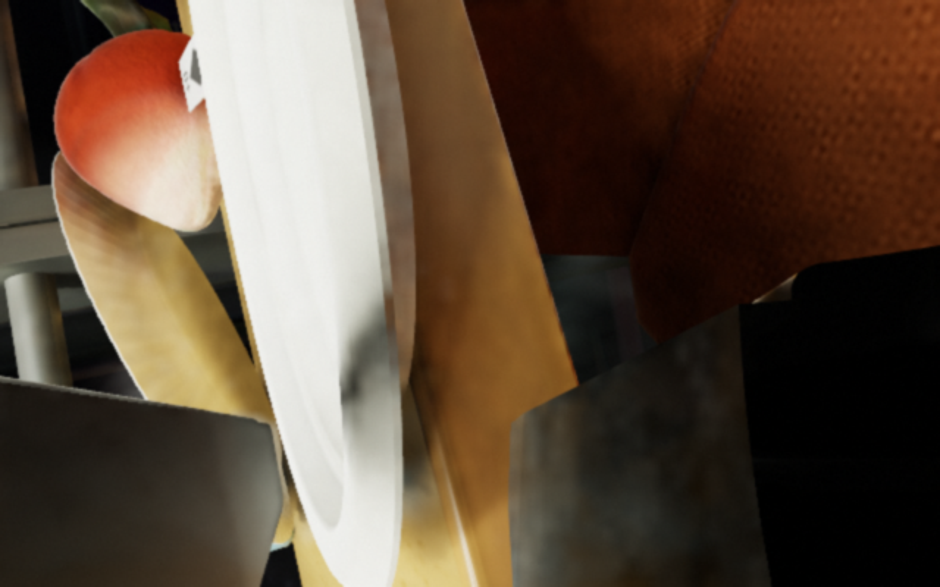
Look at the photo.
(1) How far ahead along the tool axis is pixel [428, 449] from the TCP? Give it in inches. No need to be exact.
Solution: 1 in.
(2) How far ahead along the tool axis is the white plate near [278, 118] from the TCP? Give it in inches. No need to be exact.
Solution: 5 in.
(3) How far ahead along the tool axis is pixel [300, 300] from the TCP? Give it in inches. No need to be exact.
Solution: 4 in.
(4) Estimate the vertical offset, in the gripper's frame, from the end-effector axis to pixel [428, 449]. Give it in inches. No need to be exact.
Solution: Down 1 in.
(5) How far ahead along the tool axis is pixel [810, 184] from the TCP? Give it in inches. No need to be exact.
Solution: 12 in.
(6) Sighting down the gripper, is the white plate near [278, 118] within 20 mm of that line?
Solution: Nope.
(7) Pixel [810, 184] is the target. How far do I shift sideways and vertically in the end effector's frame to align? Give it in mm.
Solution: Right 188 mm and down 88 mm.
